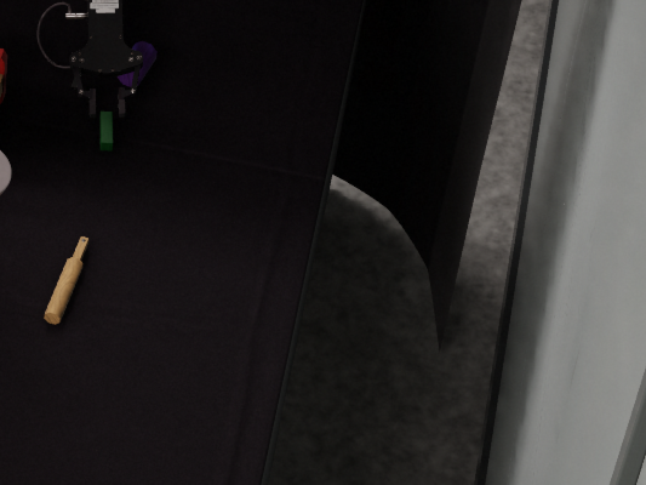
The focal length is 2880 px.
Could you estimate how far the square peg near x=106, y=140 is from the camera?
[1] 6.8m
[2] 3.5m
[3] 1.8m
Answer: [2]
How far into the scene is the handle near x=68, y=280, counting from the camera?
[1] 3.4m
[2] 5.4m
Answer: [1]
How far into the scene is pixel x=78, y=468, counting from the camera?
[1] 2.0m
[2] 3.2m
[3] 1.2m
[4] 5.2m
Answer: [2]
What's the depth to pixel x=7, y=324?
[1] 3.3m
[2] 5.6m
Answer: [1]
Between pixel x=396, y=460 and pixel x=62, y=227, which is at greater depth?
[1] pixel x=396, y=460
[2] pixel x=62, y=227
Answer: [1]
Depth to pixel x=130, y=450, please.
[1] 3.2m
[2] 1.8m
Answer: [1]
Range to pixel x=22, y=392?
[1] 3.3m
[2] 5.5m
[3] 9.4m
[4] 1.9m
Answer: [1]
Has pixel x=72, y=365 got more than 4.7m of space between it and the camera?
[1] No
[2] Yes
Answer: [1]
